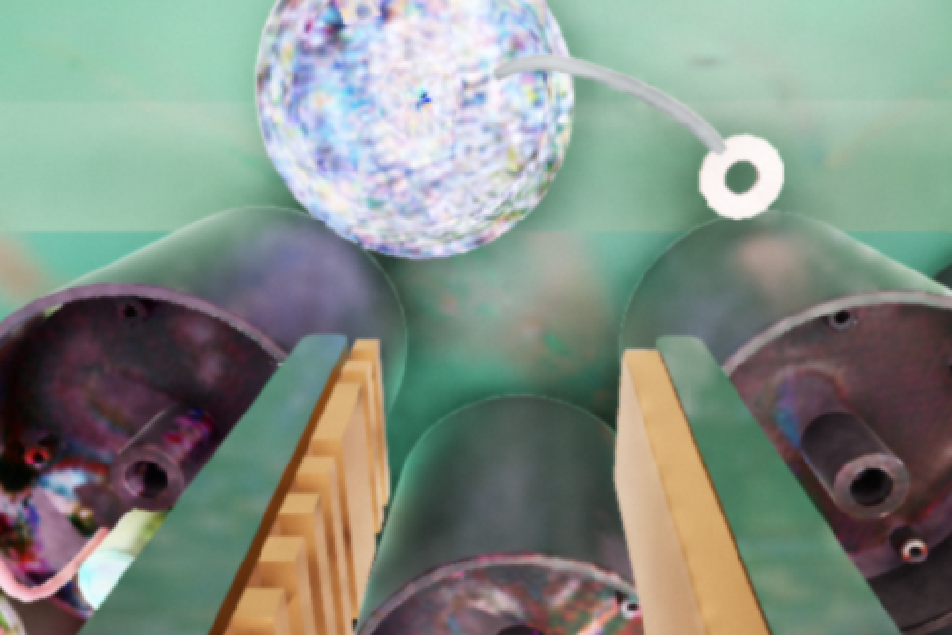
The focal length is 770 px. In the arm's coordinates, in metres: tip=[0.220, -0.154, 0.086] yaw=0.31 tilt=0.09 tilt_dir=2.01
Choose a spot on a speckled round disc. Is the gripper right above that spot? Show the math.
Speckled round disc: at (390, 67)
Going straight down, the gripper lands at: (515, 197)
Offset right in the picture ~ -0.030 m
Offset up in the picture ~ 0.030 m
Picture right, in the arm's axes = (cos(yaw), sin(yaw)) = (cos(0.31), sin(0.31)) = (0.952, 0.305)
Picture up, in the arm's axes = (-sin(yaw), cos(yaw)) = (-0.305, 0.952)
Move = offset right * picture right + offset up * picture up = -0.030 * (0.952, 0.305) + 0.030 * (-0.305, 0.952) = (-0.038, 0.019) m
Goal = tip + move = (0.220, -0.154) + (-0.038, 0.019) = (0.182, -0.135) m
Distance to move = sqrt((-0.038)**2 + 0.019**2) = 0.042 m
Lined up (within 0.02 m)? 0.042 >= 0.02, so no
